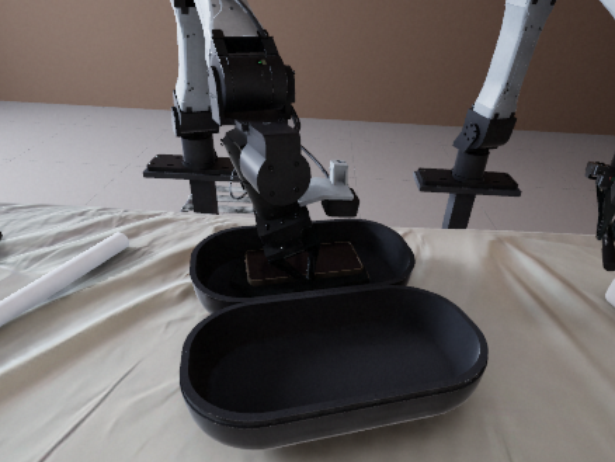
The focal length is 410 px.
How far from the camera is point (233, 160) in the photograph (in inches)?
18.25

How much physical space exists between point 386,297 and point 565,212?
1820 millimetres

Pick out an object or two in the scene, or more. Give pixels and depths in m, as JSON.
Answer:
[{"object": "black oval case", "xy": [368, 332], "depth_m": 0.480}]

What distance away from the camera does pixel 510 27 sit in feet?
2.166

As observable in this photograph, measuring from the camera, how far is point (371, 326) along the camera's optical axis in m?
0.488

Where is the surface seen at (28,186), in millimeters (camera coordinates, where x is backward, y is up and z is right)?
(-1968, 205, -1287)

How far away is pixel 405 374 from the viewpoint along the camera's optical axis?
0.415 meters

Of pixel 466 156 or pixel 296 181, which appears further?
pixel 466 156

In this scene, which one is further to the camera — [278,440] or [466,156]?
[466,156]

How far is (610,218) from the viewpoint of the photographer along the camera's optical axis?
20.80 inches

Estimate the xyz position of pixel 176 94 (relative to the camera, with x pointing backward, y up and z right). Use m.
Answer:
(-0.757, 0.245, -0.236)

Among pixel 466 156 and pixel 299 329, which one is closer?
pixel 299 329

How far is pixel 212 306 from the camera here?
48.1cm

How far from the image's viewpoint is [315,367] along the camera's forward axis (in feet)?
1.401

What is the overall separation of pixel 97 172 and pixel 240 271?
186.7 cm

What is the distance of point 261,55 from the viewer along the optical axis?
0.427 m

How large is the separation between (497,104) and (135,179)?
1802 millimetres

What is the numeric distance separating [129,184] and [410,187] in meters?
1.389
